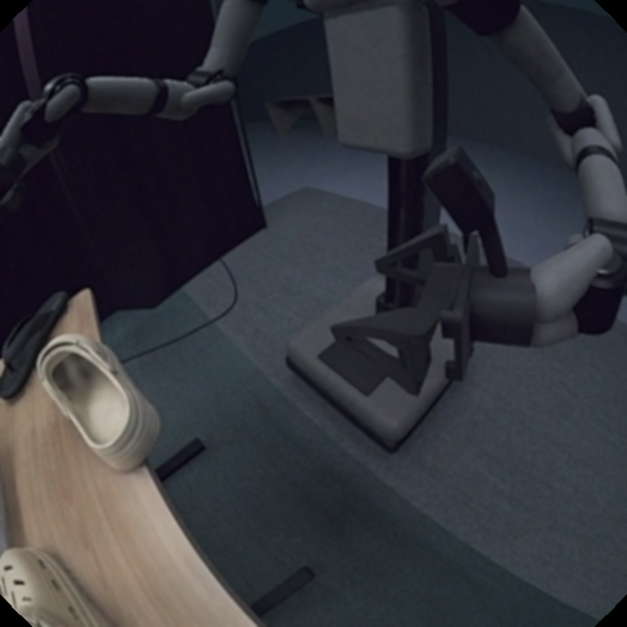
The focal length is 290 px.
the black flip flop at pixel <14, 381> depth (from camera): 32 cm
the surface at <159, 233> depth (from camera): 132 cm
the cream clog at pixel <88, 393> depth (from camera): 29 cm
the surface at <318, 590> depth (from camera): 52 cm
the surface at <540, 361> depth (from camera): 92 cm
